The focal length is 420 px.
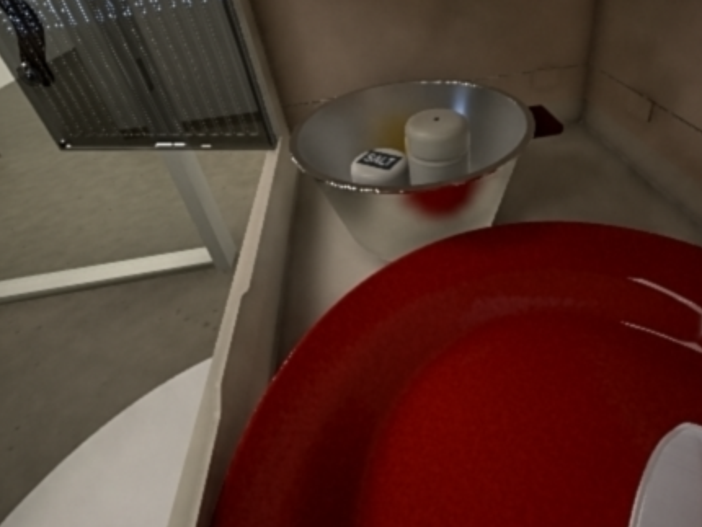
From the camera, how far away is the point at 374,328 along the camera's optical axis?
21.1 cm

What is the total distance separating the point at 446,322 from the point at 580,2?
0.287 m

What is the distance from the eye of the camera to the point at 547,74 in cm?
32.7

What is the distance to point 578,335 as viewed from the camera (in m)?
0.209

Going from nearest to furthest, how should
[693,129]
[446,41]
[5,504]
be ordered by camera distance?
[693,129] < [446,41] < [5,504]

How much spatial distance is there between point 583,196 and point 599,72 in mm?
125

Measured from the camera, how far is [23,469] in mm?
1784

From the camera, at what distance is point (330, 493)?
0.179m

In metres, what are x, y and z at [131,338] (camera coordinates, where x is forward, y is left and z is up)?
(2.110, 0.891, -0.275)

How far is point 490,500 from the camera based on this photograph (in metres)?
0.173

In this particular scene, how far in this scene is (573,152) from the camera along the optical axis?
1.070 feet

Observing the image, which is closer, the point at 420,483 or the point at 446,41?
the point at 420,483

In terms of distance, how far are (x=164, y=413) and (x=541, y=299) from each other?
841mm

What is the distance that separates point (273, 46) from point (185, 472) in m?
0.280

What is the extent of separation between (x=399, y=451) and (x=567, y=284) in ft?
0.380

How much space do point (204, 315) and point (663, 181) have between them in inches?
80.60

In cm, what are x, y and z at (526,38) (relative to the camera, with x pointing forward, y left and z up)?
(30.8, -15.0, 19.1)

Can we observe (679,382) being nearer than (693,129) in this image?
Yes

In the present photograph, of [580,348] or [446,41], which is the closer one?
[580,348]

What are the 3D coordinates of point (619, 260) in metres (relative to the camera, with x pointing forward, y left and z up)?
(0.203, -0.143, 0.002)

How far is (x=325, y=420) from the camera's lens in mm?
189

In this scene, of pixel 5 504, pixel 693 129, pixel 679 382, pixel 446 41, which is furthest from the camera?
pixel 5 504

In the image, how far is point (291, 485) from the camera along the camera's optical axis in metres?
0.172
